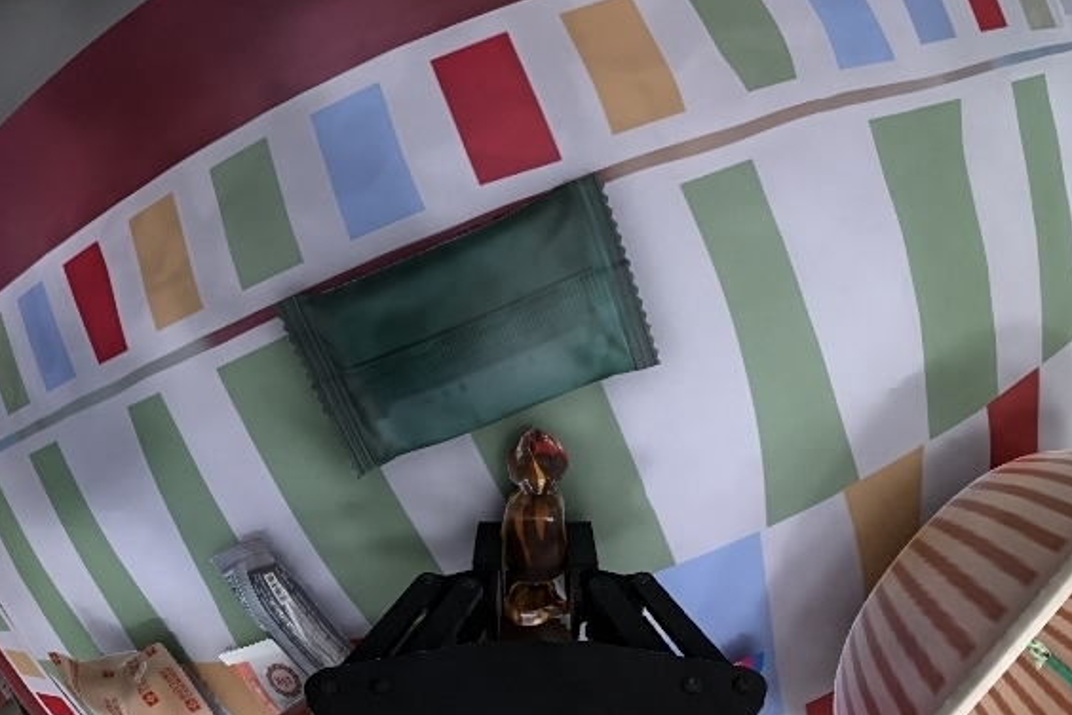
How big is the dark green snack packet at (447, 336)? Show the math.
Actual size ≈ 8.9 cm
Edge pixels: (311, 388), (629, 267)
Apparent size = sqrt((629 - 311)^2 + (388 - 267)^2) = 340 px
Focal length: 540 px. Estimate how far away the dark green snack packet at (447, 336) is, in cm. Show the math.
Depth = focal length * actual size / apparent size = 540 * 8.9 / 340 = 14.1 cm
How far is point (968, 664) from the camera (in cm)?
8.4
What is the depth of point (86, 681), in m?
0.131
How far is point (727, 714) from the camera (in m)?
0.075
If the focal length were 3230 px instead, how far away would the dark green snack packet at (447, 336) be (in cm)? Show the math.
Depth = focal length * actual size / apparent size = 3230 * 8.9 / 340 = 84.5 cm
